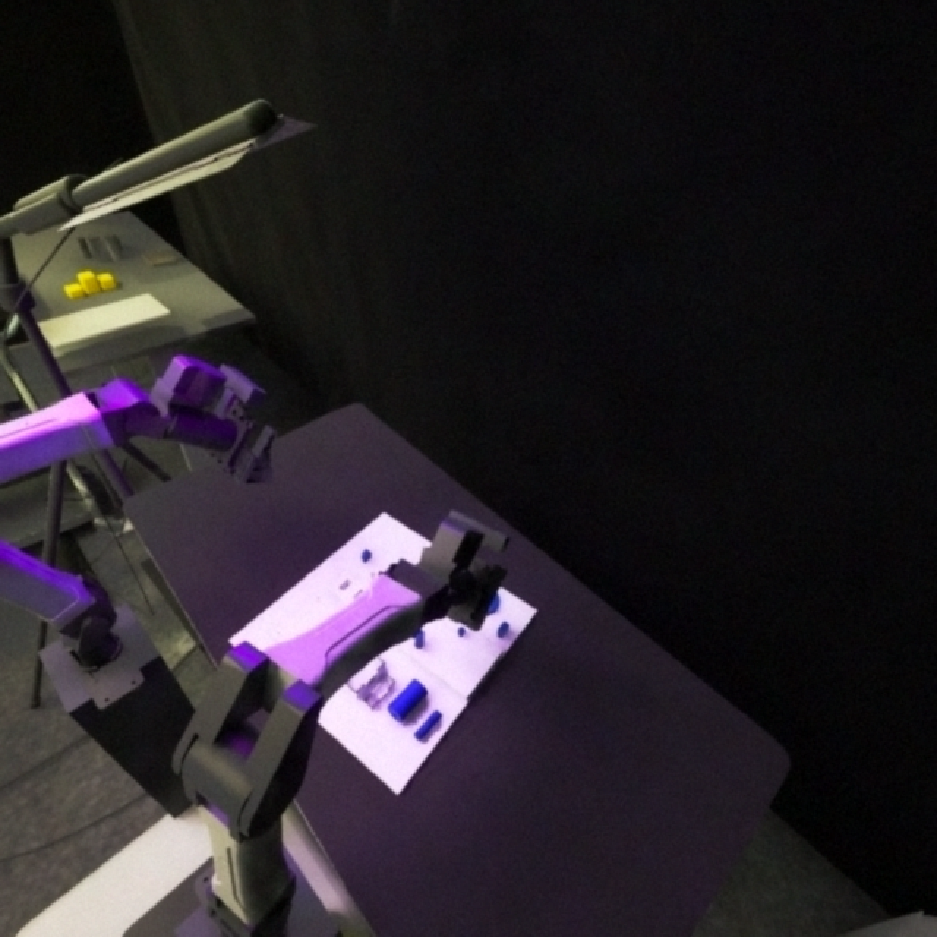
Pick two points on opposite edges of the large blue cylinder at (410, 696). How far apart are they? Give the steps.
True size ≈ 6.5 cm
Endpoints: (392, 716), (422, 683)
Size in pixels = sqrt((422 - 392)^2 + (716 - 683)^2) = 45 px
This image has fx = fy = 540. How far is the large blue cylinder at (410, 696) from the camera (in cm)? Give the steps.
Distance = focal length * true size / size in pixels = 540 * 6.5 / 45 = 78.0 cm
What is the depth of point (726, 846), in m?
0.755
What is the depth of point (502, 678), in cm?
91.4
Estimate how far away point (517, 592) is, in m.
1.043
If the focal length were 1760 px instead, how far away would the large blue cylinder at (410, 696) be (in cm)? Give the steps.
Distance = focal length * true size / size in pixels = 1760 * 6.5 / 45 = 254.2 cm
